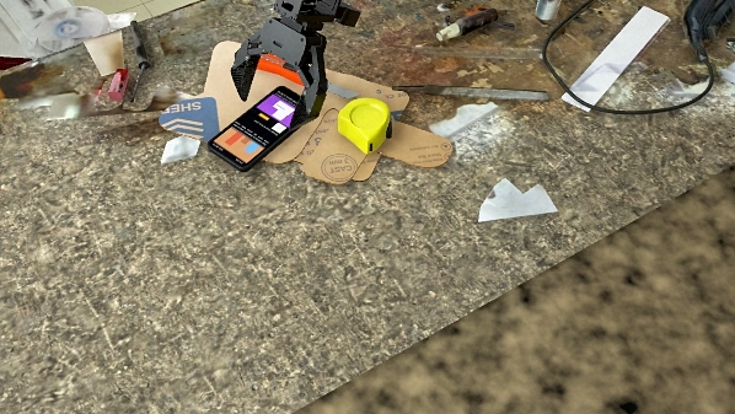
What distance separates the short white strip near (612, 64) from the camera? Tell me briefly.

Somewhere near 149 cm.

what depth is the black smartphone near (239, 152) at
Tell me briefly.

Approximately 132 cm.

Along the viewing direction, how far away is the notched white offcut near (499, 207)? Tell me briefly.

Maybe 129 cm.

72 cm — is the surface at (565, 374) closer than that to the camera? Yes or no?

no

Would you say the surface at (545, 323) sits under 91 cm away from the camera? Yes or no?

no

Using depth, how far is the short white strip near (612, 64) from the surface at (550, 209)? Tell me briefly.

Around 34 cm.

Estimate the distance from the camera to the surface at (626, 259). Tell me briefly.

The surface at (626, 259) sits about 125 cm away.

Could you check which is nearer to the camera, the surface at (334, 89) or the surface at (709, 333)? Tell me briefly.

The surface at (709, 333).

